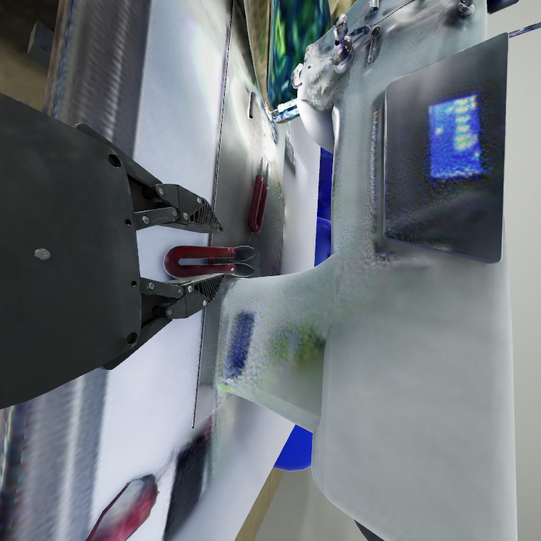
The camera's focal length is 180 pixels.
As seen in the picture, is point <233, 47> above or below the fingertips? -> Above.
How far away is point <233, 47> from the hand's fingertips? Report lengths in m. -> Roughly 0.274 meters.
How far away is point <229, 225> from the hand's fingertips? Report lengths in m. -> Roughly 0.059 meters.
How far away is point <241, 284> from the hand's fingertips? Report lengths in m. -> Roughly 0.045 meters.
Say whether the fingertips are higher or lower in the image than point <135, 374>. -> Higher.
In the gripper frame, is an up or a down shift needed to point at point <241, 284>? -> Down.
